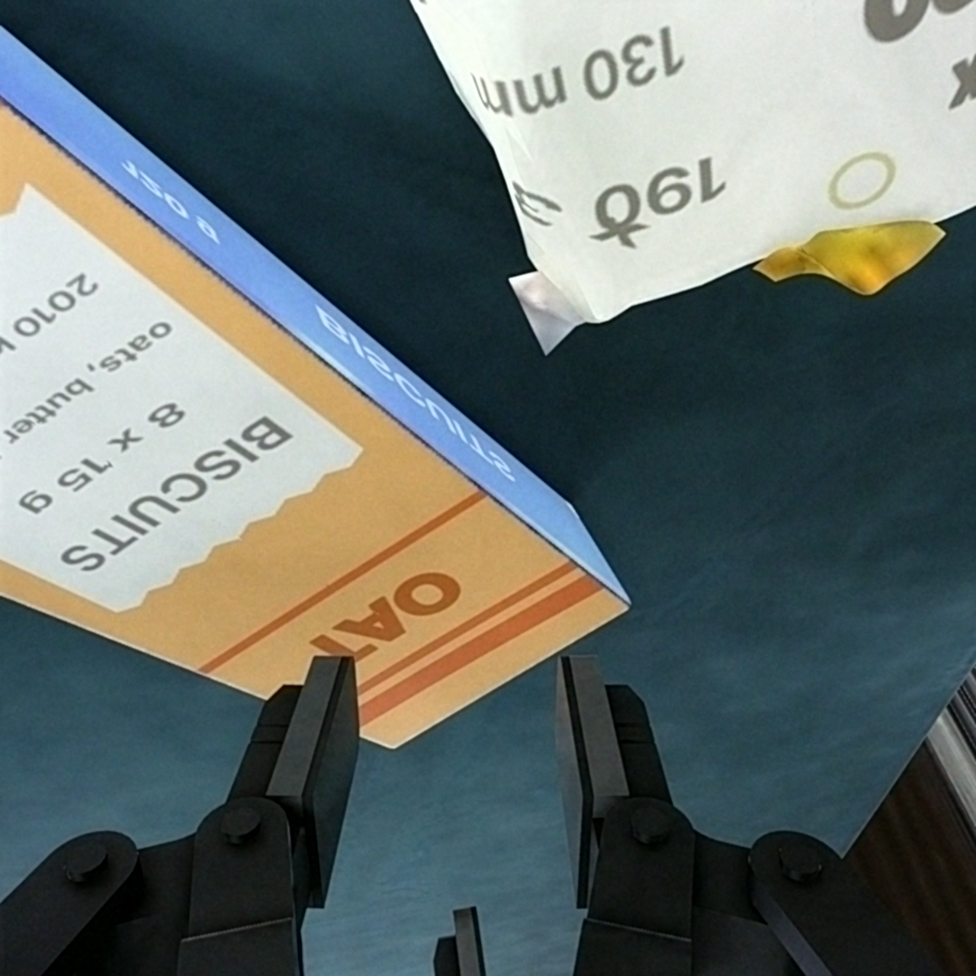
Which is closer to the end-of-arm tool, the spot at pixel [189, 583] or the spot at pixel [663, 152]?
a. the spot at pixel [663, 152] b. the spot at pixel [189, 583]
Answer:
b. the spot at pixel [189, 583]
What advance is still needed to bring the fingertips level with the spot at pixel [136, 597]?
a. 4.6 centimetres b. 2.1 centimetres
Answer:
a. 4.6 centimetres
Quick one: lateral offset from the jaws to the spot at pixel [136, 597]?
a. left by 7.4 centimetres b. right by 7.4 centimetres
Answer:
a. left by 7.4 centimetres
